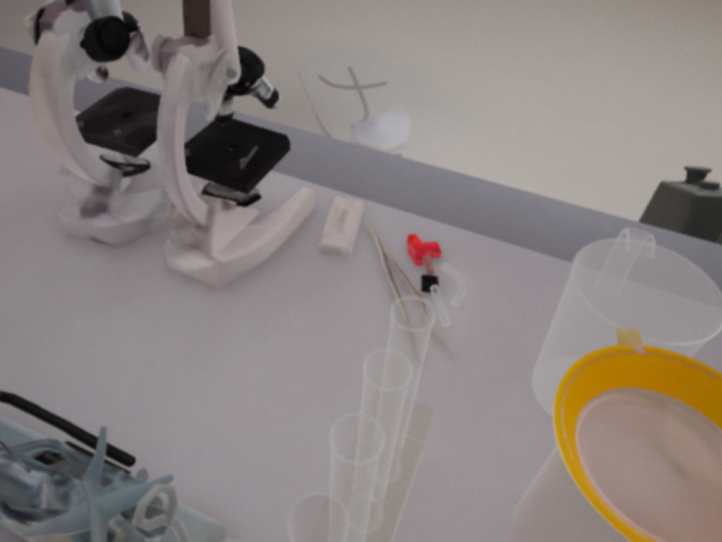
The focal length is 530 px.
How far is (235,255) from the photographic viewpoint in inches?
19.43

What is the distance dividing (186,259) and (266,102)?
16.3 cm

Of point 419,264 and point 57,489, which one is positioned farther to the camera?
point 419,264

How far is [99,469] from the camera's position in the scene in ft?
0.955

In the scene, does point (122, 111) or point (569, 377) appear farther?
point (122, 111)

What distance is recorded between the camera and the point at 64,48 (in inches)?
16.92

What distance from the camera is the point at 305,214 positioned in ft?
1.881

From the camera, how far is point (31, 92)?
0.432 m

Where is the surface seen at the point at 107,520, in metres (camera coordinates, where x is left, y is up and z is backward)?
(0.135, -0.133, -0.275)

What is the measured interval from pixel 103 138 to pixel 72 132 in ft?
0.128

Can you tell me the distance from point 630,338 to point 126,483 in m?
0.294

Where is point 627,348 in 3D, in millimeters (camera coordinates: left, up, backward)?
(-144, -42, -291)

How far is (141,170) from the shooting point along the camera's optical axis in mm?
535

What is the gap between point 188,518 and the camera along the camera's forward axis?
321 mm

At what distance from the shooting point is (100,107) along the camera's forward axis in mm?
533

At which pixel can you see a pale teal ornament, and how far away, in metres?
(71, 478), 0.329 metres

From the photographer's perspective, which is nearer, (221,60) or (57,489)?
(57,489)

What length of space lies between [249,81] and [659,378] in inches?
14.61

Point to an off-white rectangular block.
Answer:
[343,207]

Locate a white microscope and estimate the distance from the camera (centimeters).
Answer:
[188,69], 39.9 centimeters
